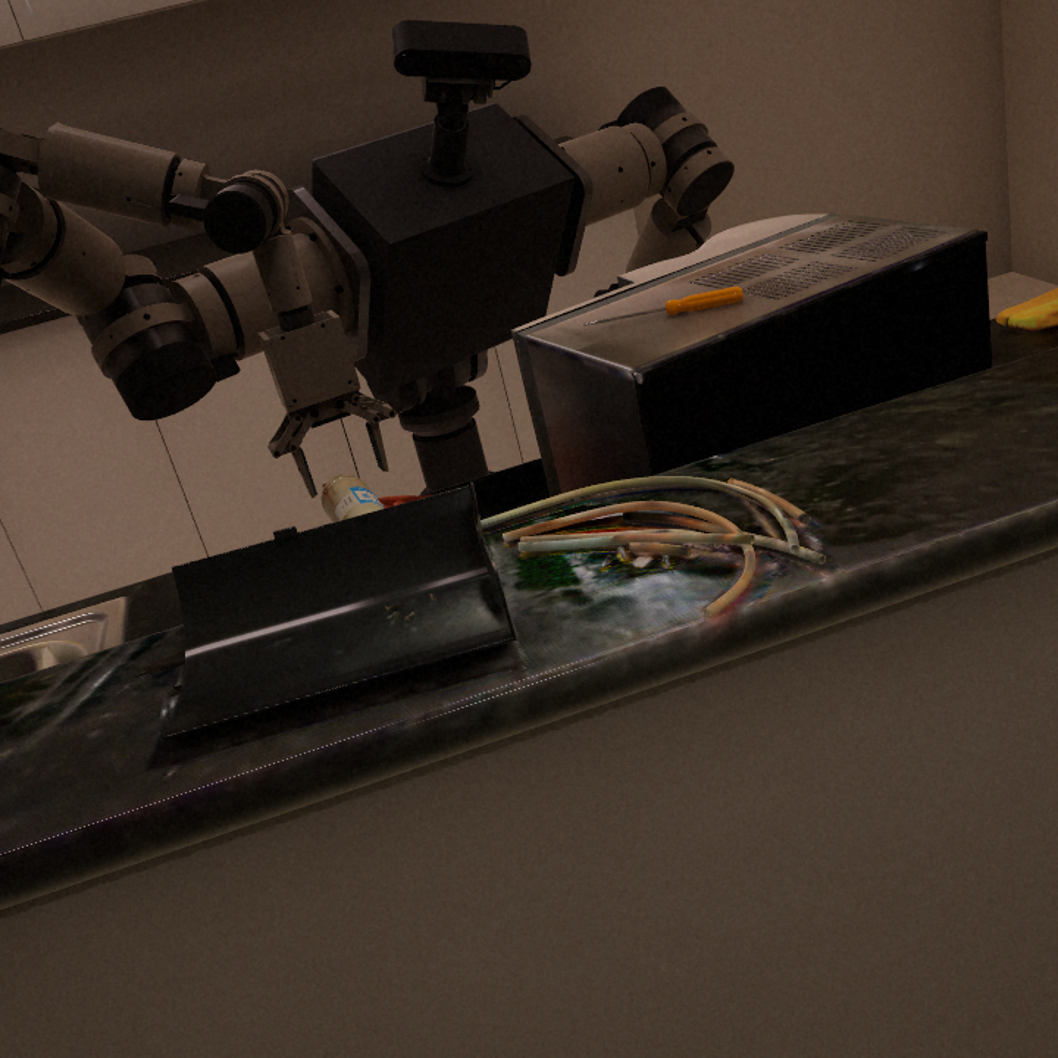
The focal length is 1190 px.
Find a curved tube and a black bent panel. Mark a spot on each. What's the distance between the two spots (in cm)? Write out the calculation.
Curved tube: at (717, 540), depth ≈ 75.4 cm
Black bent panel: at (262, 604), depth ≈ 80.6 cm
Difference across the image ≈ 30.4 cm
Depth difference = 80.6 - 75.4 = 5.2 cm
Straight-line distance = sqrt(difference across the image^2 + depth difference^2) = sqrt(30.4^2 + 5.2^2) = 30.8 cm
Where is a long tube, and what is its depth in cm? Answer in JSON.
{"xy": [667, 504], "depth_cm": 80.2}
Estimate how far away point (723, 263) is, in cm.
113.0
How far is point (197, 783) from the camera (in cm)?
65.3
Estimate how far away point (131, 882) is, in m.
0.686
